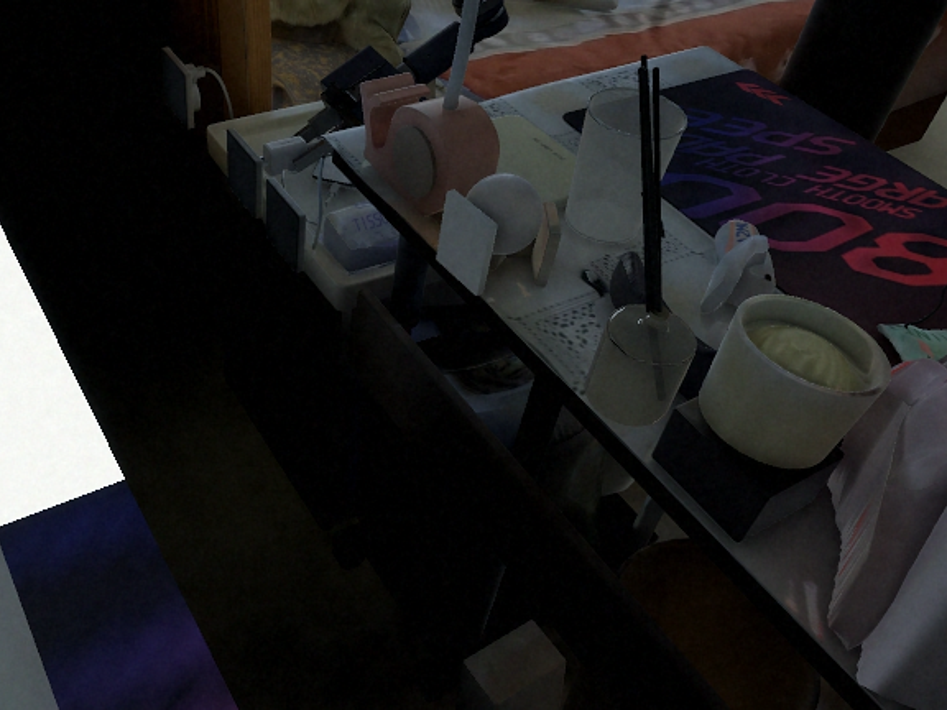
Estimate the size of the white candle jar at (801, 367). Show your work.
Real size ≈ 11.1 cm
Edges: (756, 459), (831, 309)
Size in the image = √((831 − 756)² + (459 − 309)²) = 168 px
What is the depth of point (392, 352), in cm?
104.0
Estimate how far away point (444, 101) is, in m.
0.791
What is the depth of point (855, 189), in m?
0.932
